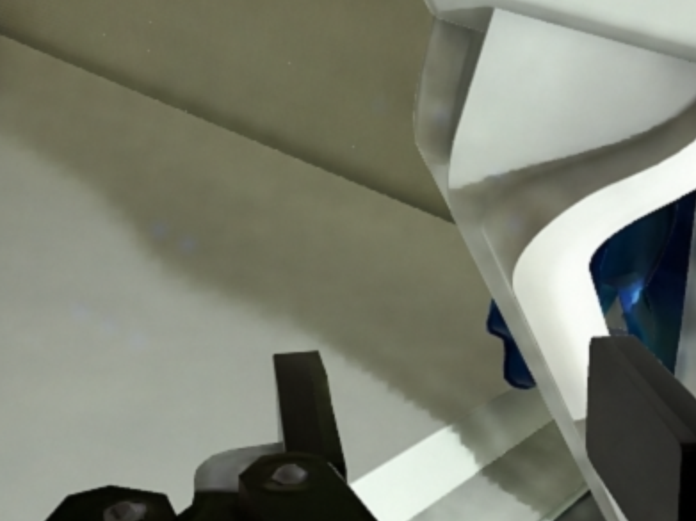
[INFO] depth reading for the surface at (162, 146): 108 centimetres
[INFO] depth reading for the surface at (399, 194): 114 centimetres
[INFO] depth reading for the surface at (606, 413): 16 centimetres
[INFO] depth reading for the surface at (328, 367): 71 centimetres
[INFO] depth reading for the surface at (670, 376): 15 centimetres
